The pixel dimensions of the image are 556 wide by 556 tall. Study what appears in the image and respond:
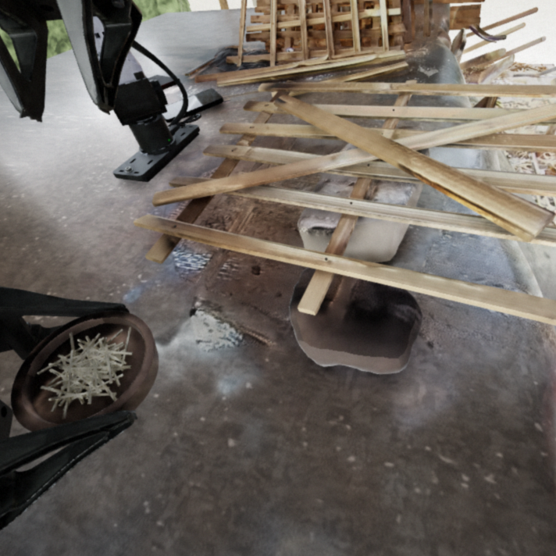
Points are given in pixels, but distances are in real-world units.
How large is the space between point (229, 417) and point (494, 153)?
2.012 feet

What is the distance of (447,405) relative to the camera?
0.274 metres

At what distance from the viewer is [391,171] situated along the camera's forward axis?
1.107 feet

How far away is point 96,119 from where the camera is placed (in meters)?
0.841

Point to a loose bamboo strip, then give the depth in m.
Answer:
[168, 195], 0.383 m

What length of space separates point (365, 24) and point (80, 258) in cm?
99.4

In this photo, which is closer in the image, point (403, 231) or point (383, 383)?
point (383, 383)

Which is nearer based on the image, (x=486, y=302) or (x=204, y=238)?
(x=486, y=302)

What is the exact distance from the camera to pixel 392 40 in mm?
856

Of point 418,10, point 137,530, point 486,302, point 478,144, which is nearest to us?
point 486,302

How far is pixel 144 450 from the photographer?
1.027 feet

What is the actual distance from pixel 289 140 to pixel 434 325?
1.548ft

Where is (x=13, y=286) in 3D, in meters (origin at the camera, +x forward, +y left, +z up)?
(0.489, 0.349, -0.005)

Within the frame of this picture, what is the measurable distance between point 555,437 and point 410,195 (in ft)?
0.843

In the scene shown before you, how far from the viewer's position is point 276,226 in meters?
0.464

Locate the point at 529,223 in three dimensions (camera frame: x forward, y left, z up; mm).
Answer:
(225, -206, 45)

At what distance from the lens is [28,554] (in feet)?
0.944

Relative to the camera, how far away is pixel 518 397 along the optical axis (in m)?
0.265
